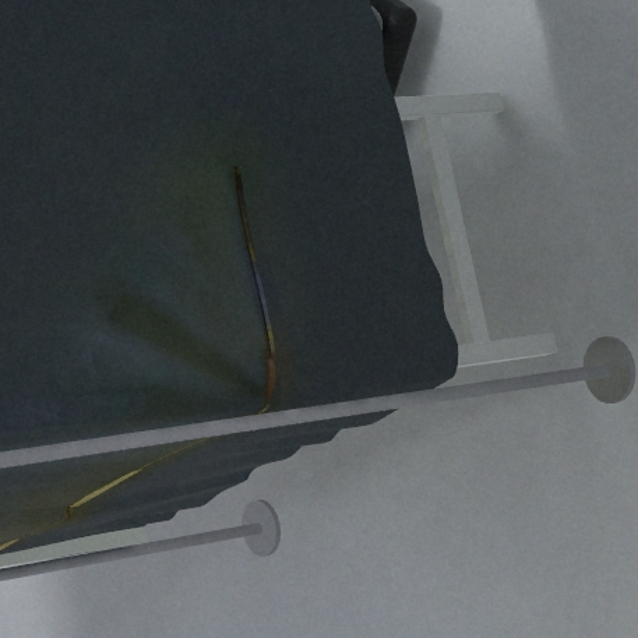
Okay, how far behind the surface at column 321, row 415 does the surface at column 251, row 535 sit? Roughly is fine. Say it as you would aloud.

one hundred twenty-six centimetres

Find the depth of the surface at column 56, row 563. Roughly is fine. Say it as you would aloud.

five hundred nine centimetres

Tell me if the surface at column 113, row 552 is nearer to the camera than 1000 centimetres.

yes

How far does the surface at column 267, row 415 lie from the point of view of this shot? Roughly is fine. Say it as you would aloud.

four hundred eight centimetres

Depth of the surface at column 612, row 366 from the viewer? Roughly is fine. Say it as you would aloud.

four hundred fifty-four centimetres

